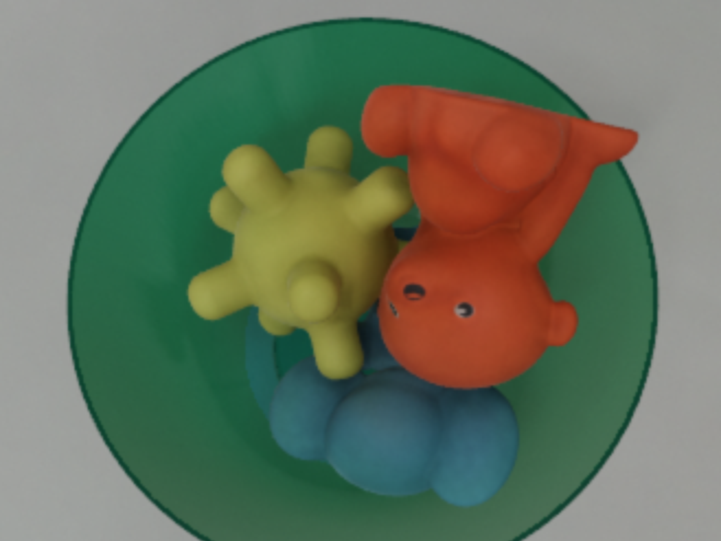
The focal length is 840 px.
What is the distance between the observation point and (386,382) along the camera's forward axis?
24.5 centimetres

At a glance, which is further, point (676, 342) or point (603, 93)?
point (603, 93)

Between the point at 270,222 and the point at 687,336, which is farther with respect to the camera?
the point at 687,336

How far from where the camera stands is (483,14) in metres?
0.332

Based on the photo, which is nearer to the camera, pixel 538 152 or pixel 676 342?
pixel 538 152

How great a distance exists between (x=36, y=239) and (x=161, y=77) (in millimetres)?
79

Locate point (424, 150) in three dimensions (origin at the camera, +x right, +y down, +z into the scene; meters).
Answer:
(0.016, -0.030, 0.211)

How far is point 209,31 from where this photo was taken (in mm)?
336

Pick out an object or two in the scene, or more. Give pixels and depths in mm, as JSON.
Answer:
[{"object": "orange toy", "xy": [513, 182], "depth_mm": 193}, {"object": "yellow toy", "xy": [325, 255], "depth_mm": 231}]

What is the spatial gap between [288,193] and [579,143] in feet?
0.259

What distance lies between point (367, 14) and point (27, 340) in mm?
179

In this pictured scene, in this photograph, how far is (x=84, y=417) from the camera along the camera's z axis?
29.3 cm

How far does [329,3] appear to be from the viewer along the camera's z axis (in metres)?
0.337

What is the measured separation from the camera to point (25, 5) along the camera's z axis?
1.131 feet

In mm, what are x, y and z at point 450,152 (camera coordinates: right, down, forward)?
(21, -28, 202)

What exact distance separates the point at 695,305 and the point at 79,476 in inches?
8.81

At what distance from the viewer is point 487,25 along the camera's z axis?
33.0cm

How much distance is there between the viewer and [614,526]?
0.895 ft
